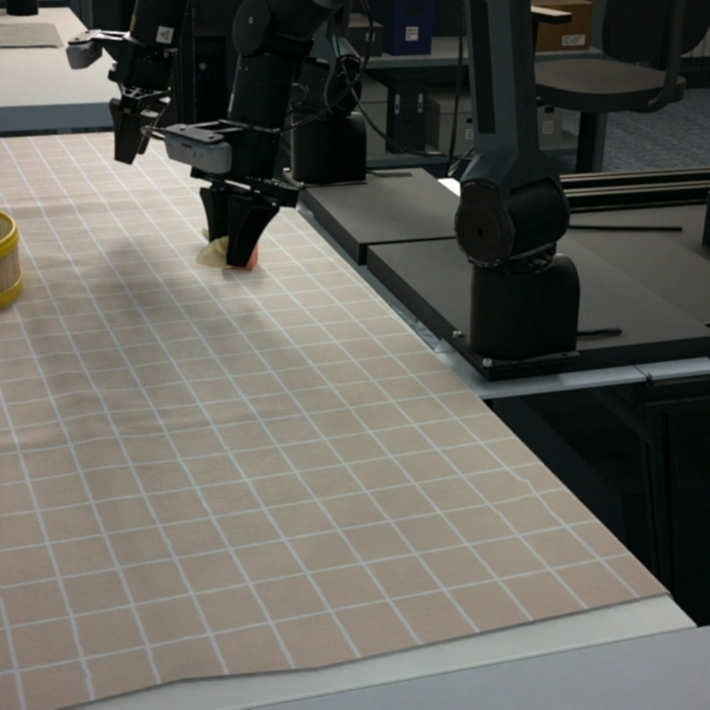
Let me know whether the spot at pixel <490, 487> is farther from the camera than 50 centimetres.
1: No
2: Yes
2
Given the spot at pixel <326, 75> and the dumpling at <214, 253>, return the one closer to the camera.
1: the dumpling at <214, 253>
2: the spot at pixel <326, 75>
1
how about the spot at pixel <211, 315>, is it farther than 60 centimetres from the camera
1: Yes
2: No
1
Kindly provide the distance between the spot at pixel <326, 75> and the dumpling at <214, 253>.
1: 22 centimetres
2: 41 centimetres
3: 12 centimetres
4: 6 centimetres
2
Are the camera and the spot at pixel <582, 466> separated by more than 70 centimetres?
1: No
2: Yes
2
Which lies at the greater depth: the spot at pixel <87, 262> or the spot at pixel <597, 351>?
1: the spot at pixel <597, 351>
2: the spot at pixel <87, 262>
2
